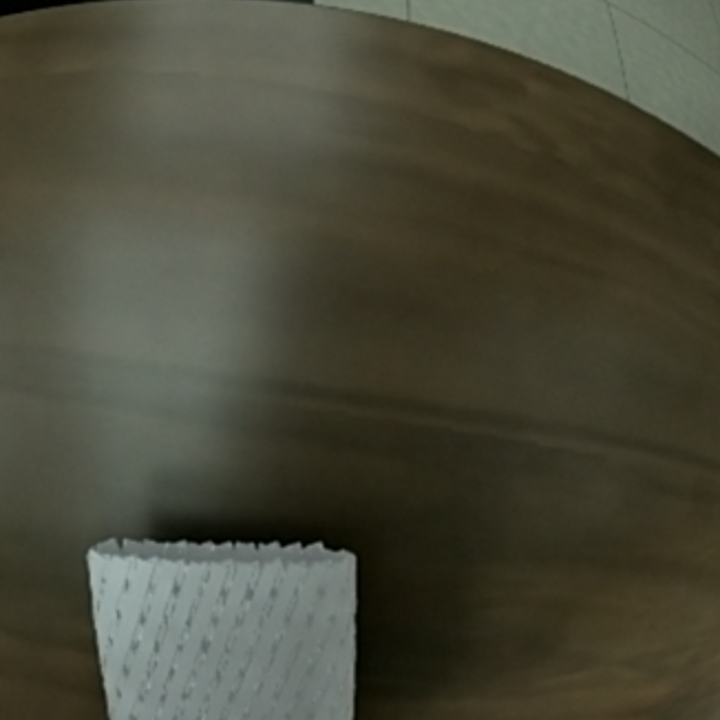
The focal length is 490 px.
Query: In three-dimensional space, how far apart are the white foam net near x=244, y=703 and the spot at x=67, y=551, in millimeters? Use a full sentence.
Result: The real-world distance between the white foam net near x=244, y=703 and the spot at x=67, y=551 is approximately 69 mm.
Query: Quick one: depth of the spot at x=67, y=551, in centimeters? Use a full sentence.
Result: The camera sees the spot at x=67, y=551 at a depth of 11.3 cm.
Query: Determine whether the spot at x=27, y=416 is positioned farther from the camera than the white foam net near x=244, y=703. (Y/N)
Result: Y.
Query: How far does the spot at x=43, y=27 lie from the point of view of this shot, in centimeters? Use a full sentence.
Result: The range from the camera to the spot at x=43, y=27 is 10.6 cm.
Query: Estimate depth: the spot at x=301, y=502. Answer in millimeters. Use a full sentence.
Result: The distance from the camera to the spot at x=301, y=502 is 129 mm.
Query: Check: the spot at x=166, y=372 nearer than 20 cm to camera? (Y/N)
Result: Y.
